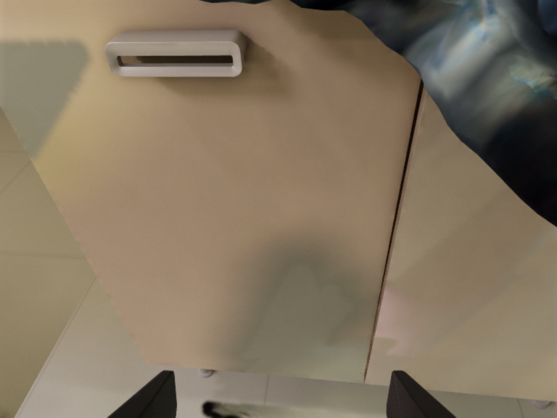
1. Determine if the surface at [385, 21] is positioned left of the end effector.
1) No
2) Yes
1
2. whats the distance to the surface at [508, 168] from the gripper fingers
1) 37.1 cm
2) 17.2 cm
2
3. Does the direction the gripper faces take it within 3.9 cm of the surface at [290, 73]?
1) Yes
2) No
2
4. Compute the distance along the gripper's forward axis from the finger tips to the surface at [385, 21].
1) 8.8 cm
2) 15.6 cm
2
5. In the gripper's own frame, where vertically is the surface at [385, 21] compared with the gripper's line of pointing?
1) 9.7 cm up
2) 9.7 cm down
1
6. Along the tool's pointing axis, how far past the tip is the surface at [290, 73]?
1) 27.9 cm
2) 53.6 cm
1
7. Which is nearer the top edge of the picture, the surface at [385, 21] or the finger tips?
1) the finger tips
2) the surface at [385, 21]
2
